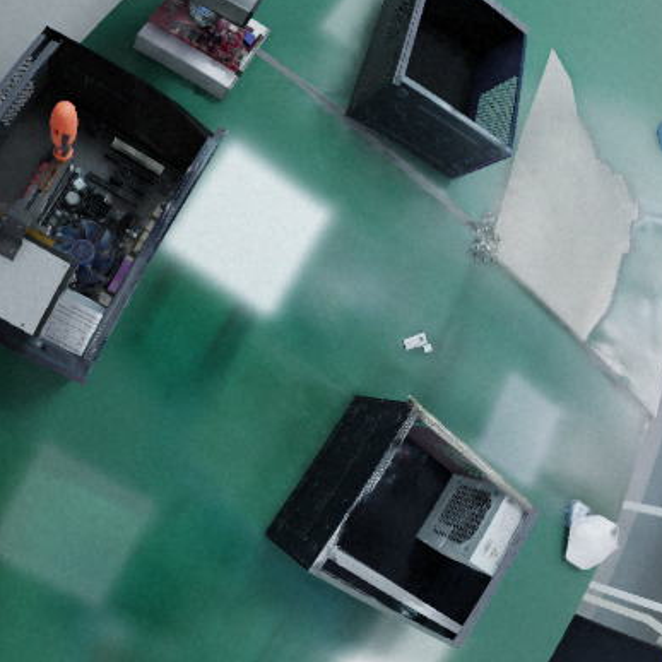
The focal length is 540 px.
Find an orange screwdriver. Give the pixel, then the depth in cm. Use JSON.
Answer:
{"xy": [57, 124], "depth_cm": 37.8}

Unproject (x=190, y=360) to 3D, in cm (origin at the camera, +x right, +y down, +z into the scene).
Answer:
(-20.4, 4.3, 77.0)

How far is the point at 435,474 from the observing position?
0.957 metres

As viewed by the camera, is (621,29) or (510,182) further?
(621,29)

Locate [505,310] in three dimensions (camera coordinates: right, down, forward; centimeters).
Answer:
(35.6, -4.1, 106.6)

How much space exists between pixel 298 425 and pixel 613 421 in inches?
34.52

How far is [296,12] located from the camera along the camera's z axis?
34.47 inches

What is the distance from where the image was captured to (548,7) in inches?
48.87

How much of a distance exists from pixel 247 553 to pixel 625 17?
195.2 centimetres

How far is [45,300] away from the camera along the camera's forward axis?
45.5 centimetres

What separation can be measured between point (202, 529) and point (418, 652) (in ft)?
1.782

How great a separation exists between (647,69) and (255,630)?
77.30 inches

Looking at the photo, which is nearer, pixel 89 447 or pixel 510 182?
pixel 89 447

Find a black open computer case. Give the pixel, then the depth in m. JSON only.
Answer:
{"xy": [478, 47], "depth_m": 1.035}

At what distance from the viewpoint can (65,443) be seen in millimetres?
681

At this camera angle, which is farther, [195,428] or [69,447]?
[195,428]

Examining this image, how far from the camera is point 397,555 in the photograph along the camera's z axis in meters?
0.917

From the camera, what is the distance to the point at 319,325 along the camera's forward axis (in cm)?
86.9

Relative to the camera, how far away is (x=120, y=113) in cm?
68.3
